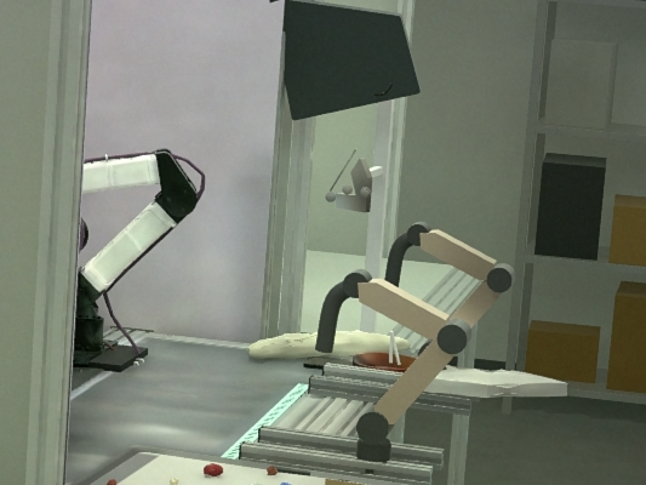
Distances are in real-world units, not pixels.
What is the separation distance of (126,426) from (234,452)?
0.750 feet

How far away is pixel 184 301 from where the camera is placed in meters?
4.21

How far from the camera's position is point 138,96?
4.18 metres

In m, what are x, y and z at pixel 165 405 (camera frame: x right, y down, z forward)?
(-0.271, 0.281, 3.597)

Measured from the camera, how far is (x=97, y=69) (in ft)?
13.74

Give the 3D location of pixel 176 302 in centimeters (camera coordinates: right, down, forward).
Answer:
(-29.6, 12.1, 421.5)

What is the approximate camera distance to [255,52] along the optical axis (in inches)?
162.21

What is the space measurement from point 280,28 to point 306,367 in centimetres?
67.2

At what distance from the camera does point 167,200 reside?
386.0cm

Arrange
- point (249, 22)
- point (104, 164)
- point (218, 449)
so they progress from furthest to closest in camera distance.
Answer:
point (249, 22) > point (104, 164) > point (218, 449)

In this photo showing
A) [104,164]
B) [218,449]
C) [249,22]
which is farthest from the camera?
[249,22]

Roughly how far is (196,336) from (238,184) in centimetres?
32.1

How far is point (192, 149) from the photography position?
13.680 feet

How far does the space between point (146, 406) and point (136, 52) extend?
88.8 centimetres

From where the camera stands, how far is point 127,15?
4162mm

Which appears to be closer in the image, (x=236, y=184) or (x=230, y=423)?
(x=230, y=423)

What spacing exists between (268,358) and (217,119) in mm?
490

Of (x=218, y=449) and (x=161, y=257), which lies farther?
(x=161, y=257)

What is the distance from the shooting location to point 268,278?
419.1 centimetres

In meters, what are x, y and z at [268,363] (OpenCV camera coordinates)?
(-0.105, 0.232, 4.013)

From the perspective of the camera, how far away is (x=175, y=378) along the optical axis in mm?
3813

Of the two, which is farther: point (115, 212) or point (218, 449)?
point (115, 212)

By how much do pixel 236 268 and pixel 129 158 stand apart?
0.41 meters
